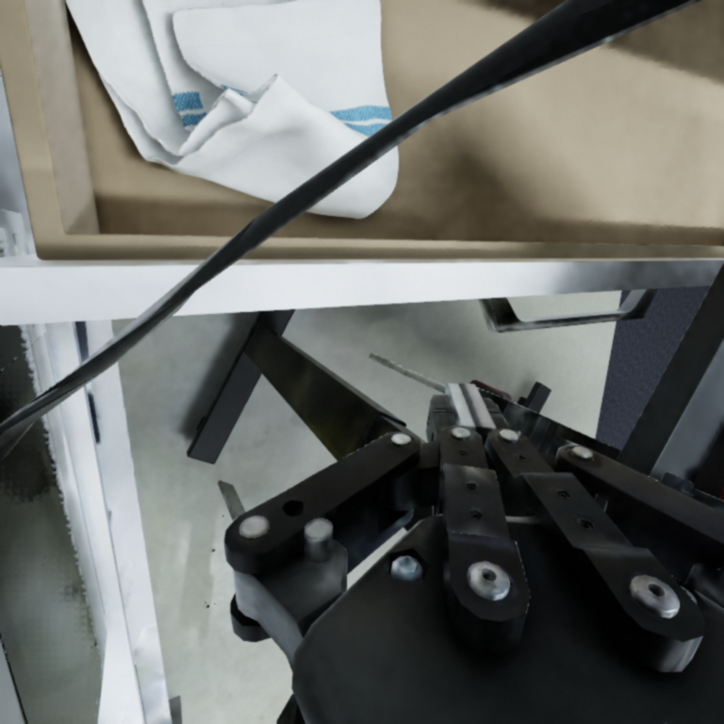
Question: How far would I have to move to get from the surface at (73, 205) to the surface at (297, 469) in a straight line? (in inches) Just the number.
Answer: 43.1

Question: What's the distance between the surface at (639, 533) and the surface at (316, 42)? (in inches) Just the number.
Answer: 12.1

Question: what is distance of the surface at (242, 475) to the camera
(in inches) Just the number.
Answer: 44.7

